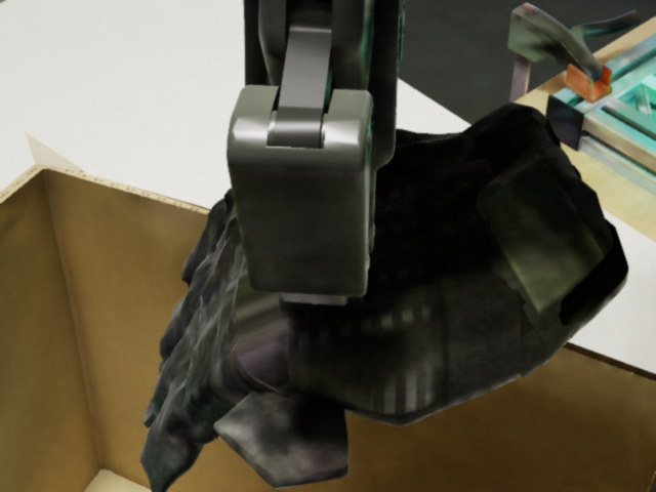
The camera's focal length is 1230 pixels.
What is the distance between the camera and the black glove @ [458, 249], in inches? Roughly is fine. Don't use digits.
thirteen inches
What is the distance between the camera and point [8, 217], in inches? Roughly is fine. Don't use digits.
nineteen inches
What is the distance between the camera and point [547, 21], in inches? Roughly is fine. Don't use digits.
forty-three inches
